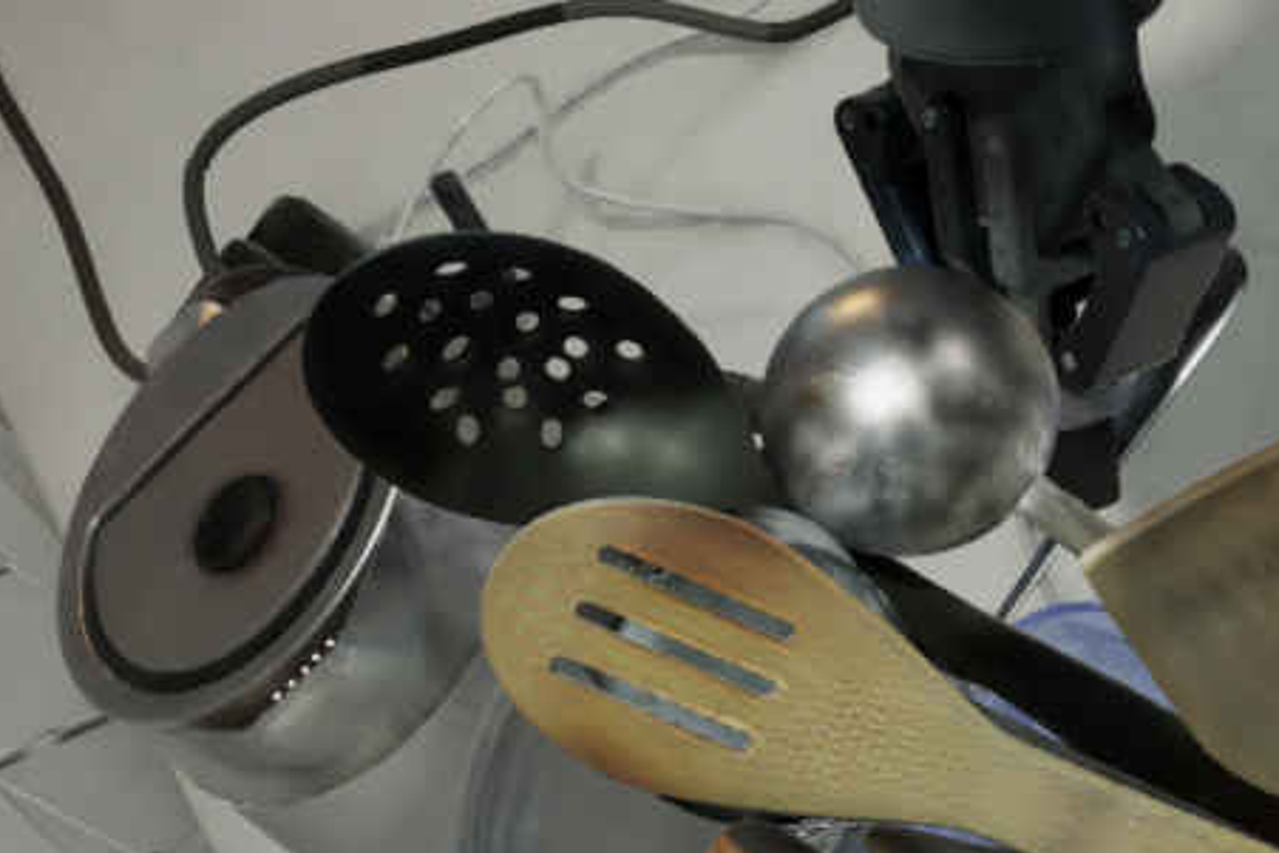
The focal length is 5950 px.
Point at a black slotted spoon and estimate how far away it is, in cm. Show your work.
Pixel: (684, 437)
Opposite edges: (306, 385), (719, 368)
Size in the image = sqrt((719 - 306)**2 + (385 - 368)**2) = 413 px
Physical size ~ 9.1 cm
Distance from the camera = focal length * physical size / size in the image = 5950 * 9.1 / 413 = 131.1 cm
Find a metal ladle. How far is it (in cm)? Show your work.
Pixel: (897, 372)
Opposite edges: (760, 412), (1059, 412)
Size in the image = 1059 - 760 = 299 px
Physical size ~ 6.6 cm
Distance from the camera = focal length * physical size / size in the image = 5950 * 6.6 / 299 = 131.3 cm
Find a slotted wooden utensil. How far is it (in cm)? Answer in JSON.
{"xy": [863, 743], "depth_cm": 127.5}
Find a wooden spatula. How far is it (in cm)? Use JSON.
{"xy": [1237, 605], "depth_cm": 115.3}
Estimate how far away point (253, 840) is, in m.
1.79
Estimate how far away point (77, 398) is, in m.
1.94
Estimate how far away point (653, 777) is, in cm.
127.3
